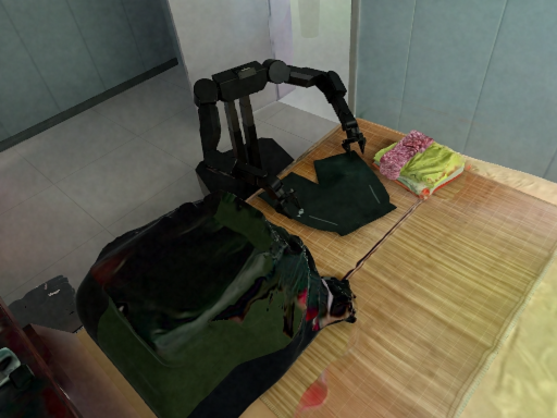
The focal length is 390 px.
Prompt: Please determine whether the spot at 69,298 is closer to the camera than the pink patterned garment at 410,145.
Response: yes

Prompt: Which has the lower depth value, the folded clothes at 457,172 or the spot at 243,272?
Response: spot at 243,272

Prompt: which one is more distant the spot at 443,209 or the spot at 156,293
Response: spot at 443,209

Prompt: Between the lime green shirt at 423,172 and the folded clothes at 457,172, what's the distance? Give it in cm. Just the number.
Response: 20

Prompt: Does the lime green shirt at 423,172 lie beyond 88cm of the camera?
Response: yes

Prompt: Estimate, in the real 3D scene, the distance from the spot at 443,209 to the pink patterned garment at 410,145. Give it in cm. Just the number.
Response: 37

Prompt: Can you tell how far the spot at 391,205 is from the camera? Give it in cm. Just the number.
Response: 188

